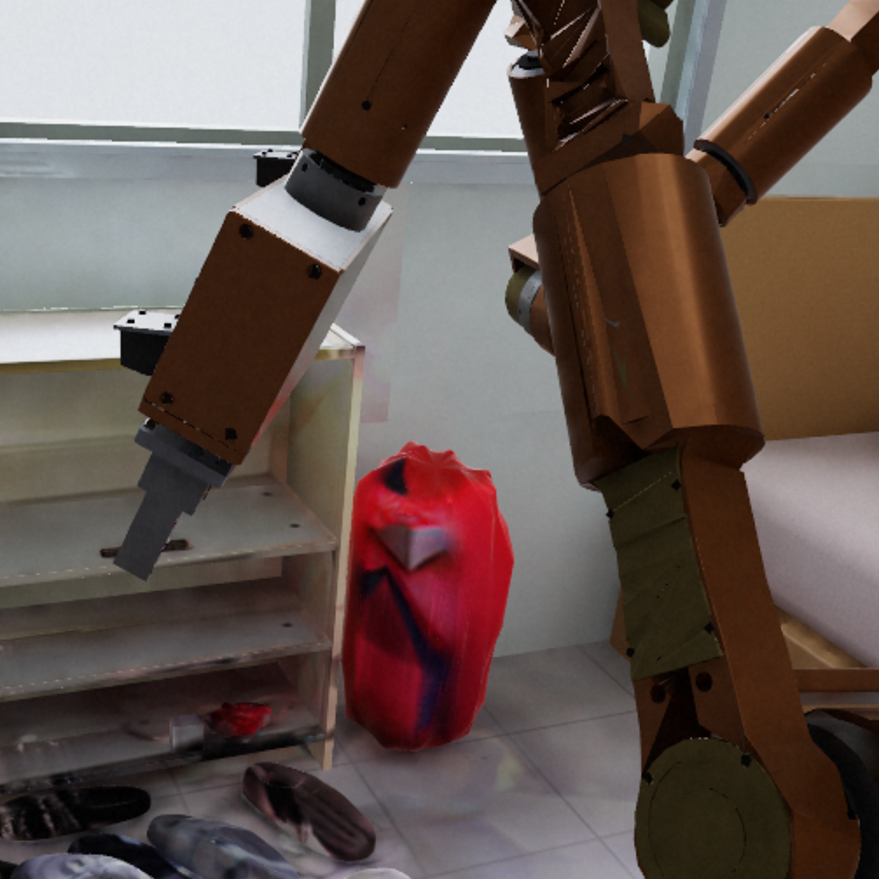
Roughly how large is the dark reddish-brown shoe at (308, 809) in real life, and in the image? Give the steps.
True size ≈ 24.9 cm
Edge pixels: (246, 768), (373, 852)
Size in the image = √((373 - 246)² + (852 - 768)²) = 152 px
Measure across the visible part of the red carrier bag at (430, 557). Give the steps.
True size ≈ 49.3 cm
Edge pixels: (416, 751), (439, 451)
Size in the image = √((439 - 416)² + (751 - 451)²) = 301 px
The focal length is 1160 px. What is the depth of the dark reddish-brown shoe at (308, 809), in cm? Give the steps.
Distance from the camera = focal length × true size / size in the image = 1160 × 24.9 / 152 = 190.0 cm
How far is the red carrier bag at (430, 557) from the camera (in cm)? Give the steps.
Distance from the camera = focal length × true size / size in the image = 1160 × 49.3 / 301 = 190.0 cm
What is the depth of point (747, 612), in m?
0.344
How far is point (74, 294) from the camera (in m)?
1.696
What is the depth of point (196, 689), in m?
2.009
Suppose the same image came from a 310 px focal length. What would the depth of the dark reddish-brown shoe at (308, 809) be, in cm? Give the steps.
Distance from the camera = focal length × true size / size in the image = 310 × 24.9 / 152 = 50.8 cm
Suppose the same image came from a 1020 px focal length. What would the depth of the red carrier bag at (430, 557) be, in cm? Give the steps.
Distance from the camera = focal length × true size / size in the image = 1020 × 49.3 / 301 = 167.1 cm
